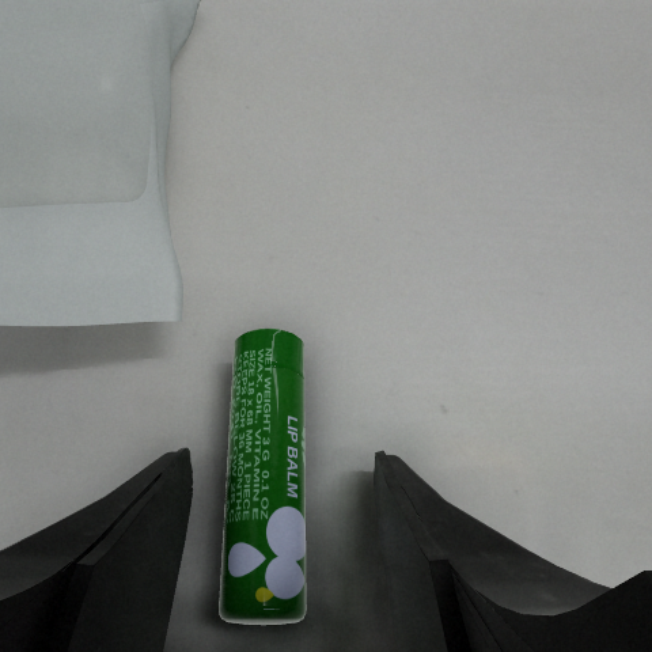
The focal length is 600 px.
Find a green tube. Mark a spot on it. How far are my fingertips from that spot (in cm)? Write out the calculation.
Where the fingertips would meet: at (288, 446), depth ≈ 14.2 cm
Green tube: at (260, 348), depth ≈ 15.3 cm
Forward = object depth - fingertip depth = 15.3 - 14.2 = 1.1 cm
Right of the fingertips ≈ -0.7 cm
Down from the fingertips ≈ -2.3 cm
Total distance = √(forward² + right² + down²) = √(1.1² + (-0.7)² + (-2.3)²) = 2.6 cm
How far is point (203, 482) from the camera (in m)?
0.157
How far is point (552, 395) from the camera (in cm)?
16.6
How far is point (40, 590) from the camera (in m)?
0.075
